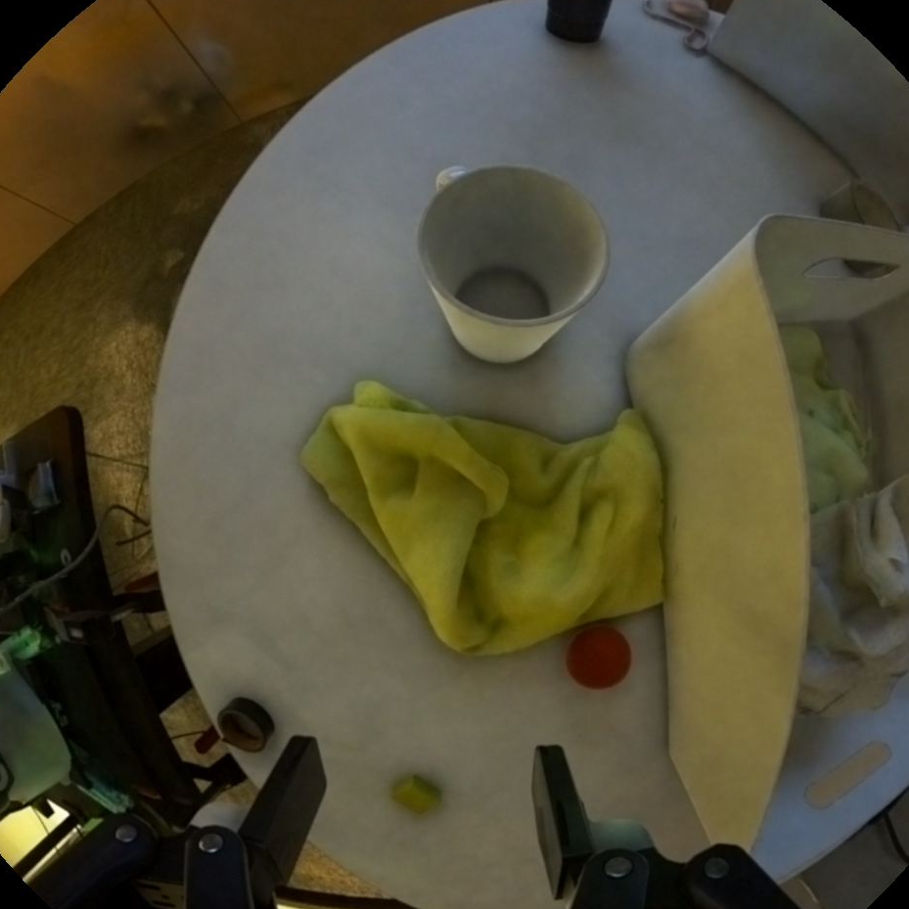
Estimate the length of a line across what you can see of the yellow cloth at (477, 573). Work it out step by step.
True size ≈ 14.7 cm
Opposite edges: (468, 655), (494, 422)
Size in the image = √((494 - 468)² + (655 - 422)²) = 234 px
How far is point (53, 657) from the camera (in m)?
0.259
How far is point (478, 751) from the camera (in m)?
0.276
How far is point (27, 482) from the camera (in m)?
0.239
